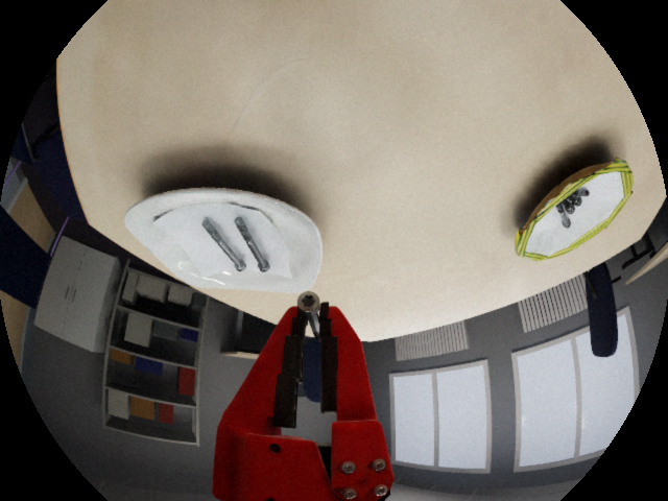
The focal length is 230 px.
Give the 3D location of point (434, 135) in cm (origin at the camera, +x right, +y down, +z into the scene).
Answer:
(5.4, -6.1, 10.5)

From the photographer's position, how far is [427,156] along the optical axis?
0.388 ft

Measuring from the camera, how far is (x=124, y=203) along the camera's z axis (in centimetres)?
13.6

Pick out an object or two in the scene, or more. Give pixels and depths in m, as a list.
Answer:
- long grey bolt (307,307): 0.097 m

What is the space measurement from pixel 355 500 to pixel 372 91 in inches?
6.18

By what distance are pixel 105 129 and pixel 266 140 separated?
109 mm

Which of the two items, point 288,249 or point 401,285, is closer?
point 288,249

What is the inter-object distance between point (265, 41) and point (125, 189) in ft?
0.496

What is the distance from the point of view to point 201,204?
125mm

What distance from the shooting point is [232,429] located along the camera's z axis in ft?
0.208

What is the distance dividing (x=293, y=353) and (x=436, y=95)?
0.446 ft

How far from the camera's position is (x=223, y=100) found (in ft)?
0.281

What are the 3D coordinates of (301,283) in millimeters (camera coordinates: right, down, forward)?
(-30, 30, 209)

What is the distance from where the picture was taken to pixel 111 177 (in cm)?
11.1

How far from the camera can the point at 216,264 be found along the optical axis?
201 millimetres

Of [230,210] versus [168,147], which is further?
[230,210]

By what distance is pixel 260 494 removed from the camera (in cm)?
4.2
